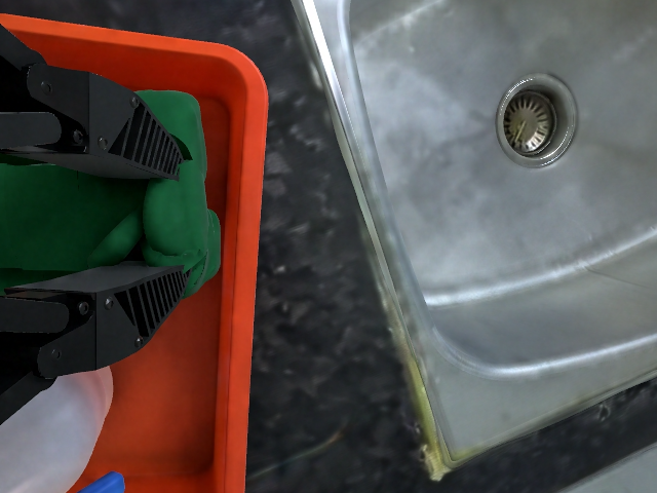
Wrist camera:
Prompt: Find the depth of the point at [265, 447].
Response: 12.7 in

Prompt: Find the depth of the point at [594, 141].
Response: 22.4 in

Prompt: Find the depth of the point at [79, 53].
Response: 8.8 in

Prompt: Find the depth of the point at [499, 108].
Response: 21.2 in

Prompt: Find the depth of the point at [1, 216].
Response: 6.9 in

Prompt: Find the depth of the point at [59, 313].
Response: 4.2 in

